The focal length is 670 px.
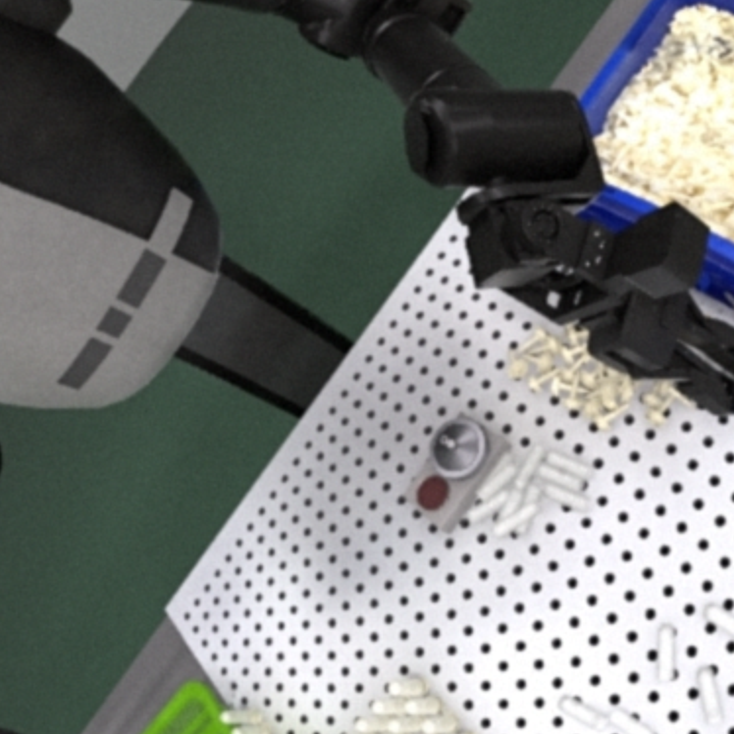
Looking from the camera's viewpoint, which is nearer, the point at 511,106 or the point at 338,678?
the point at 511,106

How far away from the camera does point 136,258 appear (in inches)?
19.20

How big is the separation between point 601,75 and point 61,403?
25.42 inches

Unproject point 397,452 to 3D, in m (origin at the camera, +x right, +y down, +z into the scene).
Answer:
(0.032, 0.089, 0.707)

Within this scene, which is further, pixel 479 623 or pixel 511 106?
pixel 479 623

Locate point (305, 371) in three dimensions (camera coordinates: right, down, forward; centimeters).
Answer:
(-9.1, 0.7, 99.4)

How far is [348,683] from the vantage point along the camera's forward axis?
0.63 metres

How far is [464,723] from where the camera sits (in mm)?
550

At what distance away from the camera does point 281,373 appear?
967 mm

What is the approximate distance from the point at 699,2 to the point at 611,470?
56.9 cm

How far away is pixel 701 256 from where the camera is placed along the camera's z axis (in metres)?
0.37

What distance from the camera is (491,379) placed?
0.68 metres

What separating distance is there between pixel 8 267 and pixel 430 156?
0.31 metres

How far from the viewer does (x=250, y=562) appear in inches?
29.83

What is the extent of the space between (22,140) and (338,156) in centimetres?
186.7

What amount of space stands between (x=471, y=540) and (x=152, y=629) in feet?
5.12

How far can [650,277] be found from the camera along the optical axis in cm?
38.2

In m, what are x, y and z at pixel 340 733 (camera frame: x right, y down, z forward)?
(-0.018, 0.367, 0.608)

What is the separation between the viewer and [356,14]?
1.964 feet

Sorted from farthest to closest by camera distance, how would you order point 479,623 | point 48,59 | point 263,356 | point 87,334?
point 263,356, point 479,623, point 87,334, point 48,59

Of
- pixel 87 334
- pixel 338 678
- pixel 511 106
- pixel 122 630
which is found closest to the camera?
pixel 511 106

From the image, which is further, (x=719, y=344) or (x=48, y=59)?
(x=719, y=344)

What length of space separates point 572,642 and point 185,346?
0.58m
